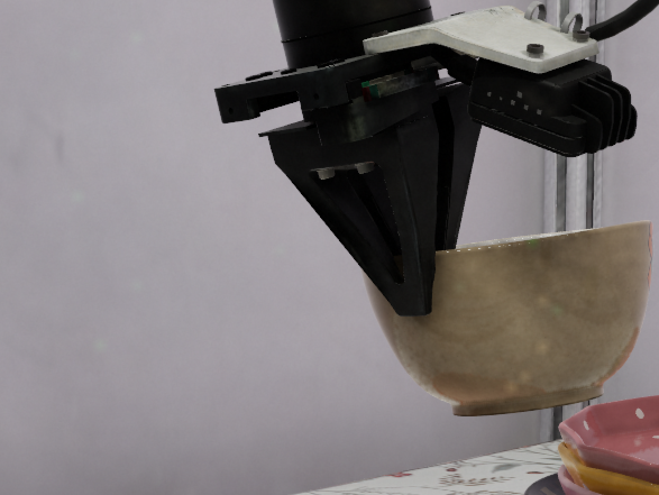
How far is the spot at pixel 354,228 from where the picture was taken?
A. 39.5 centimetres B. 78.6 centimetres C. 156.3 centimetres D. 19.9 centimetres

B. 78.6 centimetres

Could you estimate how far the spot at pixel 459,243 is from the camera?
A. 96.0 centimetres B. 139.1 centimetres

B. 139.1 centimetres

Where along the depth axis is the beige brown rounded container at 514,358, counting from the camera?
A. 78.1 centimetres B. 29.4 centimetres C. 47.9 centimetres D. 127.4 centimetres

A. 78.1 centimetres

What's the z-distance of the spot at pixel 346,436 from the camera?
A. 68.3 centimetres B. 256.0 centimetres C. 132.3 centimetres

C. 132.3 centimetres

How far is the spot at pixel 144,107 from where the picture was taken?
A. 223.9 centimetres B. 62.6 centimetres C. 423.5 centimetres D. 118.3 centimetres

D. 118.3 centimetres

